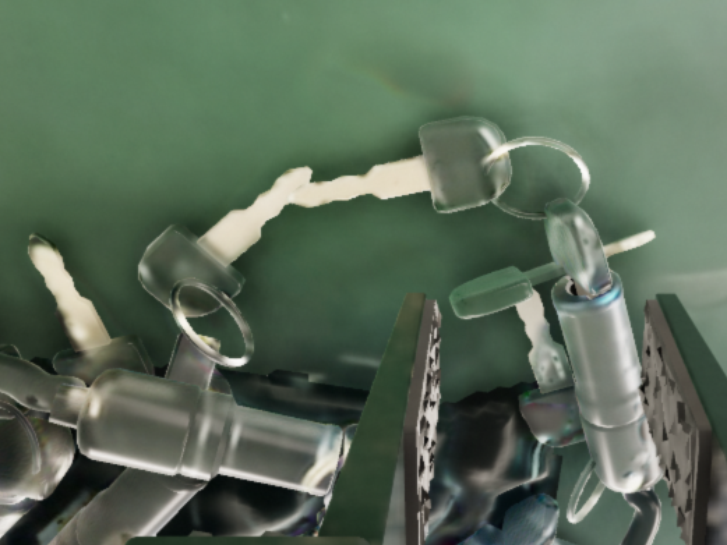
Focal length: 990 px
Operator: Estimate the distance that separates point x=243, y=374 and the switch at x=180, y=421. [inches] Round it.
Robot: approx 2 in
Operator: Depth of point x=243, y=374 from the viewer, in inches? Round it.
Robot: About 11 in.
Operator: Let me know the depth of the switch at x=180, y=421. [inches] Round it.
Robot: Somewhere near 9 in.
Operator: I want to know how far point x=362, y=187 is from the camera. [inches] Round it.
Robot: 9 in from the camera.
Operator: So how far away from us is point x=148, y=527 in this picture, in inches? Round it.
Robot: That's 10 in.
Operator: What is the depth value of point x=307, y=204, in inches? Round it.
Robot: I'd estimate 9 in.
